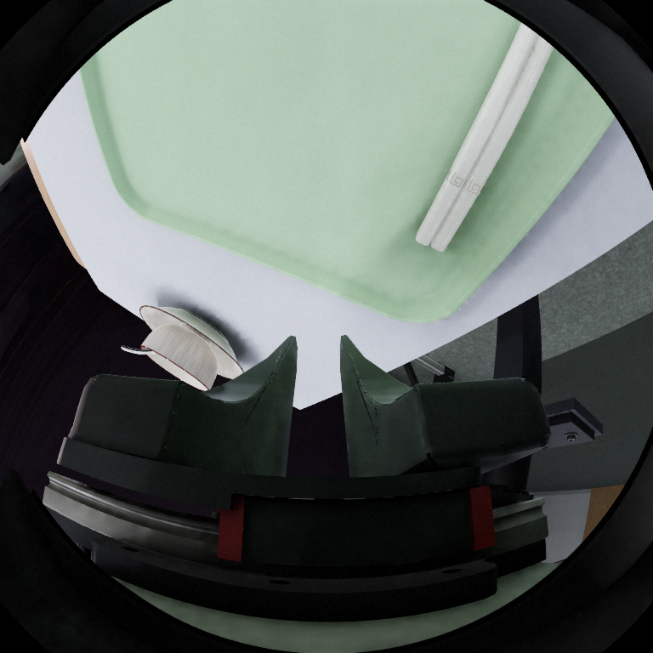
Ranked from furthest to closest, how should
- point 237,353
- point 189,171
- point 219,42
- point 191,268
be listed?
point 237,353, point 191,268, point 189,171, point 219,42

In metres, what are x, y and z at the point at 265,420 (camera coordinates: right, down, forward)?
(-0.018, 0.028, 0.083)

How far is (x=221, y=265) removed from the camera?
239 mm

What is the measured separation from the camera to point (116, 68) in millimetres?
93

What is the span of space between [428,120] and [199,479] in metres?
0.127

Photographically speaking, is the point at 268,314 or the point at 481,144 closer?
the point at 481,144

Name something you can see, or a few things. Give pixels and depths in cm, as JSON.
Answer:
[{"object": "white chopstick", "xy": [451, 193], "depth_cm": 10.6}]

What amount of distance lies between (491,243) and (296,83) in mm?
113

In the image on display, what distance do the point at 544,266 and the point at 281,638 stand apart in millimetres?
168

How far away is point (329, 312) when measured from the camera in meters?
0.237

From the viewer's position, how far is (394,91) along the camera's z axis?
0.278ft

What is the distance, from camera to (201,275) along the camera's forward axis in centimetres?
26.7

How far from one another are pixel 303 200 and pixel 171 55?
11.1 centimetres

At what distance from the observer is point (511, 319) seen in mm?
382

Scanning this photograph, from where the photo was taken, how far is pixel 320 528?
2.6cm

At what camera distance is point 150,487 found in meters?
0.027

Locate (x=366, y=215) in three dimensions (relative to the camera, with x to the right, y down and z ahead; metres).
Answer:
(0.021, -0.057, 0.142)

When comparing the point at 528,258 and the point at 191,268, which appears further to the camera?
the point at 191,268
